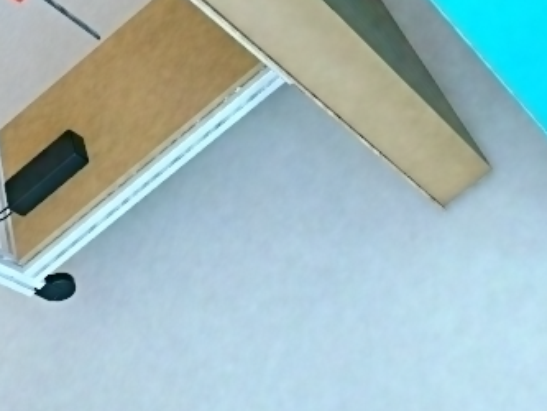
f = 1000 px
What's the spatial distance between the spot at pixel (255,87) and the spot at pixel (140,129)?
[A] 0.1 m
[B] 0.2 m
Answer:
B
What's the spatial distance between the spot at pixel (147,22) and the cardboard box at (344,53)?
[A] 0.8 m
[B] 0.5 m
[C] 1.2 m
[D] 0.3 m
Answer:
A
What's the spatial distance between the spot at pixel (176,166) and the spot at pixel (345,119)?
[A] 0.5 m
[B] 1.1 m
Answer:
A
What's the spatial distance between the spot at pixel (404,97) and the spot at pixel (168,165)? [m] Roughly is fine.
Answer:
0.6 m
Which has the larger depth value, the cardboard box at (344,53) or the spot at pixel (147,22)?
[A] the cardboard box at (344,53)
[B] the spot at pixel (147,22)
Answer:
B
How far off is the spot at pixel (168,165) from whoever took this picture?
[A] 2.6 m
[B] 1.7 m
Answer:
B
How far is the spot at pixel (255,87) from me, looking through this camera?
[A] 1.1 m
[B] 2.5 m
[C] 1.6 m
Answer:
C
